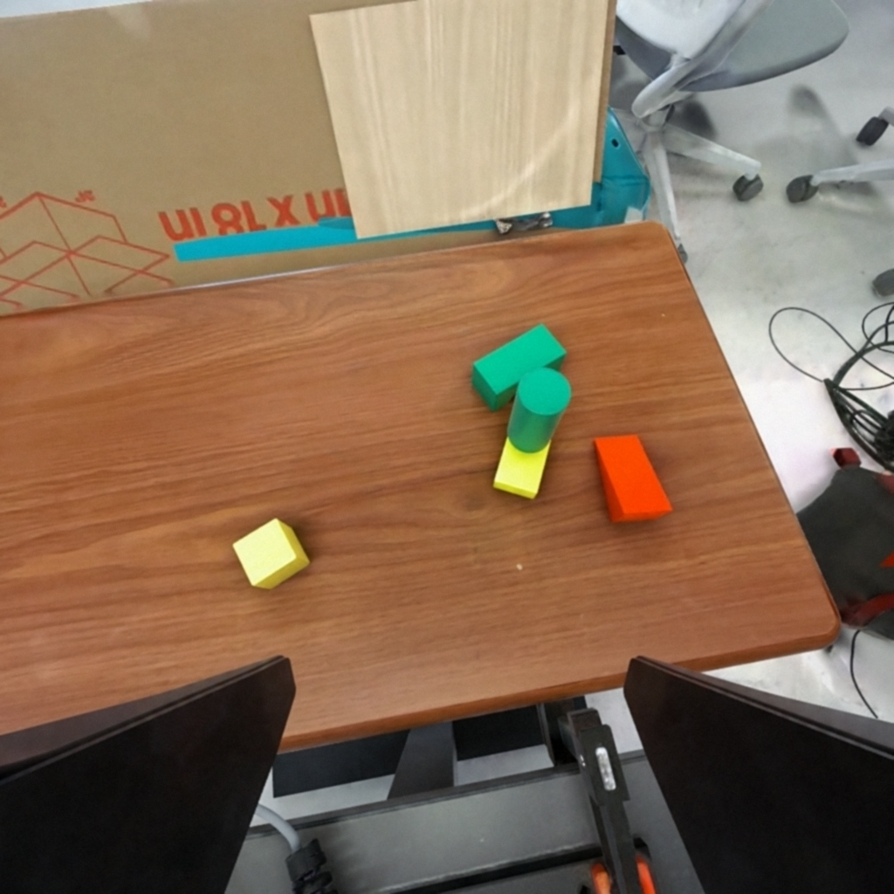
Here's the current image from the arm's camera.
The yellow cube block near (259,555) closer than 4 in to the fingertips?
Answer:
No.
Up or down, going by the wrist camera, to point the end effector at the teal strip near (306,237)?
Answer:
Up.
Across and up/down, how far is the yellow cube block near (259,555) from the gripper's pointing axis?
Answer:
Left by 4.5 in; down by 3.5 in.
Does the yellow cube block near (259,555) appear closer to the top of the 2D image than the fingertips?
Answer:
Yes.
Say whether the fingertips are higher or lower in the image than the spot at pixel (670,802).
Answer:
Higher.
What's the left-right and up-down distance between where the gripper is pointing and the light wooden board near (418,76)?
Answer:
Left by 1.0 in; up by 7.3 in.
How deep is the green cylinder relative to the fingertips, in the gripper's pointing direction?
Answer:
6.8 in.
